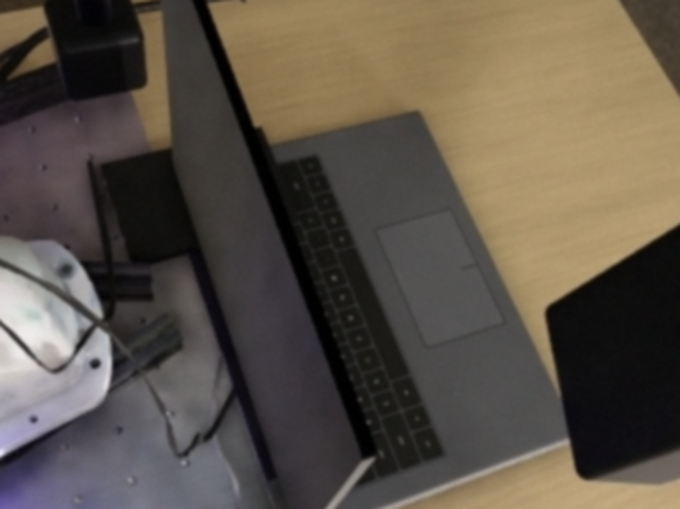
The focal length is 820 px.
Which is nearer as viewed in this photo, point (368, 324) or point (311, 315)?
point (311, 315)

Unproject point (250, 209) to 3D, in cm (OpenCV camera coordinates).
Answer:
(-4.7, -2.4, 43.0)

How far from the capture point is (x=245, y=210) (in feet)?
1.467

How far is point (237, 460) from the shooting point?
60.8 centimetres

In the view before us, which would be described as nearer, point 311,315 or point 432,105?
point 311,315

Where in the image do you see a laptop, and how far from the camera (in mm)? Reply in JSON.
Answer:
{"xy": [404, 286], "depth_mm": 687}

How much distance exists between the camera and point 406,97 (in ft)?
2.636

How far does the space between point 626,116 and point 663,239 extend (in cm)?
58.5

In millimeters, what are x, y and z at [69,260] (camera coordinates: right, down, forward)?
(-205, 5, 619)

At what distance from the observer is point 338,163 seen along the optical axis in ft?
2.403

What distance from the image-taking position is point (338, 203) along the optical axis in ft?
2.342

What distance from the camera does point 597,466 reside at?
0.300 meters

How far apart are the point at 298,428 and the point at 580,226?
410 mm

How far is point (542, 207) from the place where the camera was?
2.526 ft

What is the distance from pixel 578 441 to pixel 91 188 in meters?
0.490

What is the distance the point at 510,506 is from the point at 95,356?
0.339m

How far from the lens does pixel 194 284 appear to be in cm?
66.7
